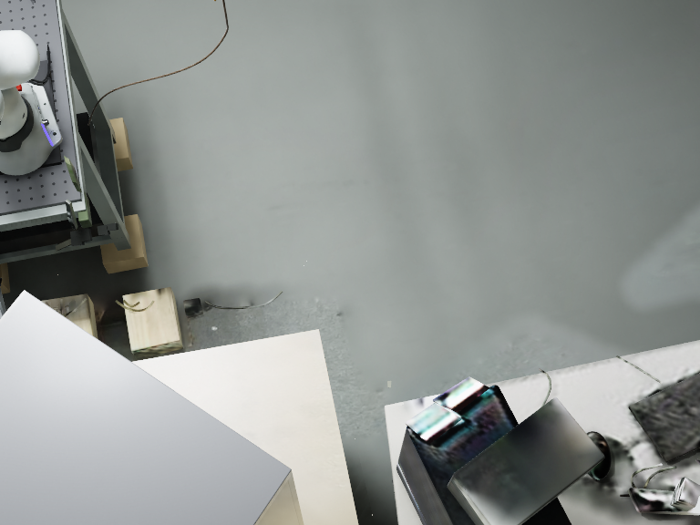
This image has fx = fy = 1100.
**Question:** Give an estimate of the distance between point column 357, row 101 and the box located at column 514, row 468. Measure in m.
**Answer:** approximately 1.89 m

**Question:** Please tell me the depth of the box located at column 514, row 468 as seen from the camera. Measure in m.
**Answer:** approximately 1.84 m

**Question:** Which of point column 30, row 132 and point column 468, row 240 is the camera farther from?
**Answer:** point column 468, row 240

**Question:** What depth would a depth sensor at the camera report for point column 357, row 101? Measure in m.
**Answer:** approximately 3.50 m

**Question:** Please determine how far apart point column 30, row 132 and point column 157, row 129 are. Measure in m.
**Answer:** approximately 1.15 m

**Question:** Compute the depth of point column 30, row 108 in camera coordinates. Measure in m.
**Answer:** approximately 2.31 m

